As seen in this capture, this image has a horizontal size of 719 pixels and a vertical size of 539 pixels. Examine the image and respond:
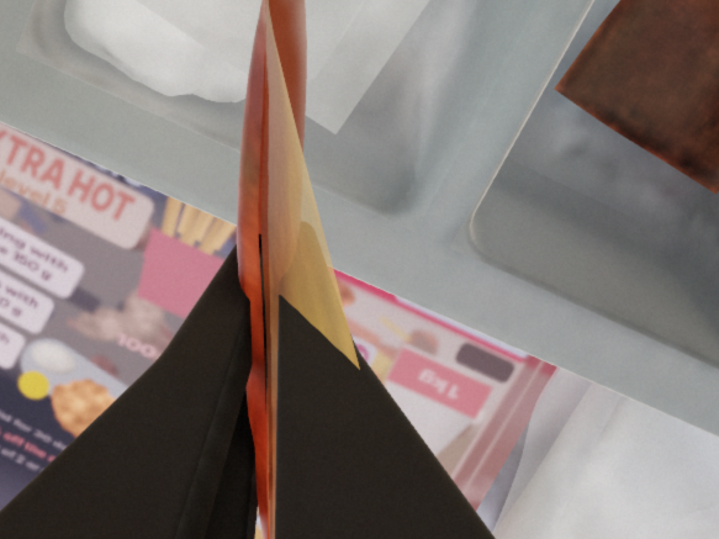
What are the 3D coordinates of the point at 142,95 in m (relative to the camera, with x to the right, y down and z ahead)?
(-0.053, -0.042, 0.223)

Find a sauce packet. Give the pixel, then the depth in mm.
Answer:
(273, 79), 90 mm

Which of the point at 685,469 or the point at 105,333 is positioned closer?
the point at 105,333

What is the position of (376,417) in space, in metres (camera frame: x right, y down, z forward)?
(0.002, 0.013, 0.083)

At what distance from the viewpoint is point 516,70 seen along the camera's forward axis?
0.223m

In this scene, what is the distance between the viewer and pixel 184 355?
0.097m

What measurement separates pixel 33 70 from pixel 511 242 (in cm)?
13.4

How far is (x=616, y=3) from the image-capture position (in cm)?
28.3

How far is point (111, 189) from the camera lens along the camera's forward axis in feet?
0.927

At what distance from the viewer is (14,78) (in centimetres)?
21.6

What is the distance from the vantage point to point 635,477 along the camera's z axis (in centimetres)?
32.5

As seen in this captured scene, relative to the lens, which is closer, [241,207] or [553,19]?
[241,207]

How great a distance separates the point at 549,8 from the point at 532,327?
84 mm

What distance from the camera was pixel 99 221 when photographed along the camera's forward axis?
28.6 centimetres

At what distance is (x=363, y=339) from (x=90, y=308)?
0.088 metres

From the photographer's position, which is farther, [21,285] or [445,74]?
[21,285]

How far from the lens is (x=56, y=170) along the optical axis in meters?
0.280

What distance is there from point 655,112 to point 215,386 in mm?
235
